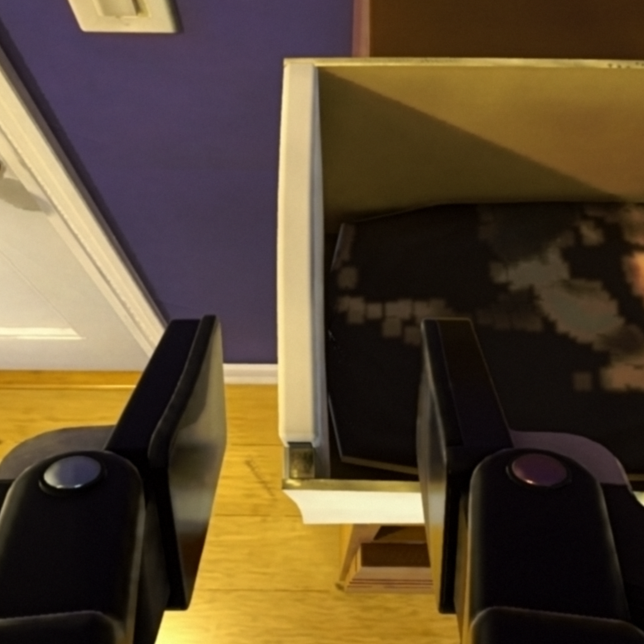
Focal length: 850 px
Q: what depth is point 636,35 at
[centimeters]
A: 27.1 centimeters.
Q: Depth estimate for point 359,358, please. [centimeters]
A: 21.5 centimeters.
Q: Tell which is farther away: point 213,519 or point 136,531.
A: Point 213,519.
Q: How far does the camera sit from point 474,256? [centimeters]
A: 22.2 centimeters.
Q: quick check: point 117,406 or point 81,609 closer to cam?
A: Point 81,609.
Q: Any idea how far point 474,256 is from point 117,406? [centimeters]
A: 161.0 centimeters.
